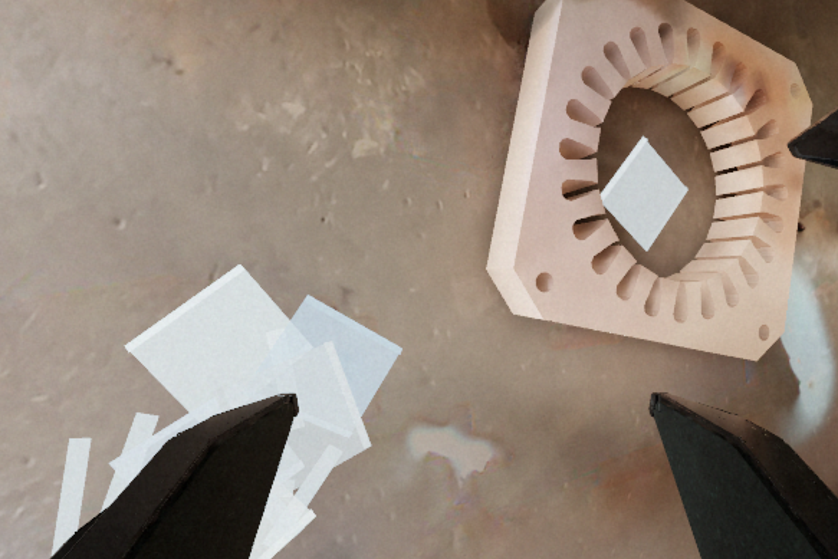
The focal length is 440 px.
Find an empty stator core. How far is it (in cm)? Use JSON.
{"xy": [579, 43], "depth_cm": 14.9}
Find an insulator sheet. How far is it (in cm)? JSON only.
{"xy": [660, 193], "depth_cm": 18.6}
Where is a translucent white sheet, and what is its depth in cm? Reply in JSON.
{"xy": [288, 529], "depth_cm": 12.2}
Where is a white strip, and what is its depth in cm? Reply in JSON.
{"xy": [66, 523], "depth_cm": 11.3}
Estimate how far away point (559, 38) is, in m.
0.15
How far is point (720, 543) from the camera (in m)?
0.07
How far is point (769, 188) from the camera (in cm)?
19.1
